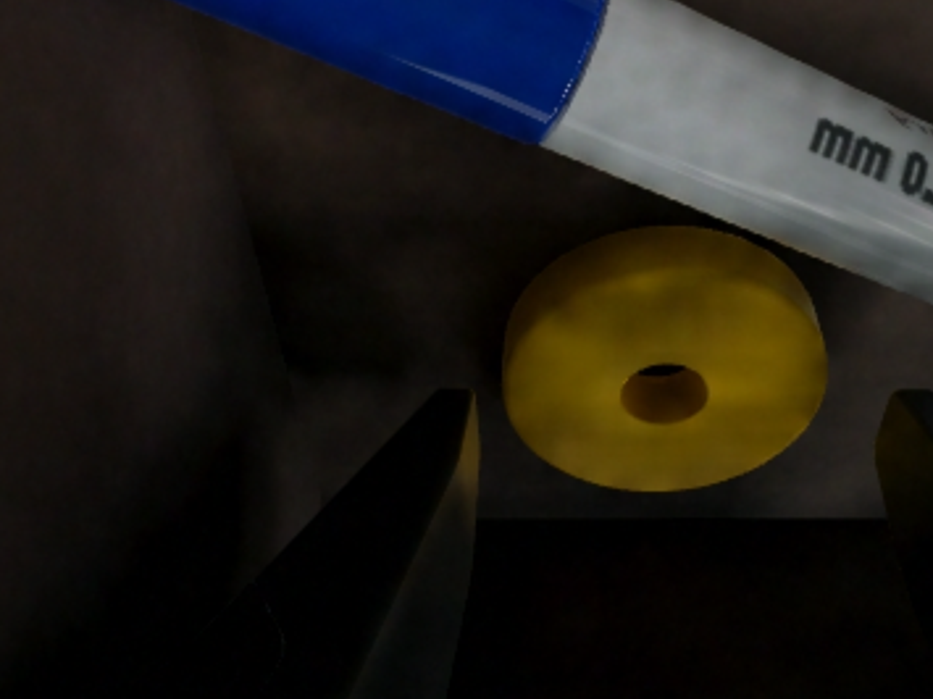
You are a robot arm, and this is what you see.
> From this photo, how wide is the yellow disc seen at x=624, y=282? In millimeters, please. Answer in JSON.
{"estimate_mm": 35}
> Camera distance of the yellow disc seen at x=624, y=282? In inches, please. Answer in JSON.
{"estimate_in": 3.7}
